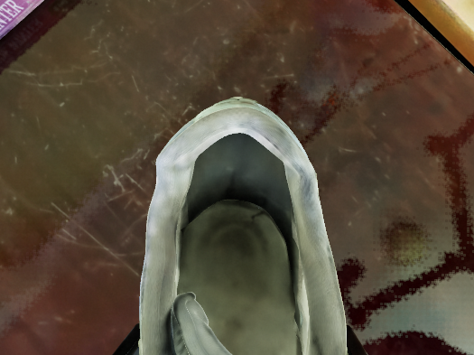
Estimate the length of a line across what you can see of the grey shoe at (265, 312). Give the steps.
Real size ≈ 7.1 cm
Edges: (139, 329), (342, 302)
Apparent size = √((342 − 139)² + (329 − 302)²) = 205 px
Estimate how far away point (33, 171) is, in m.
0.240
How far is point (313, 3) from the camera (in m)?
0.246
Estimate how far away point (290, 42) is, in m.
0.245
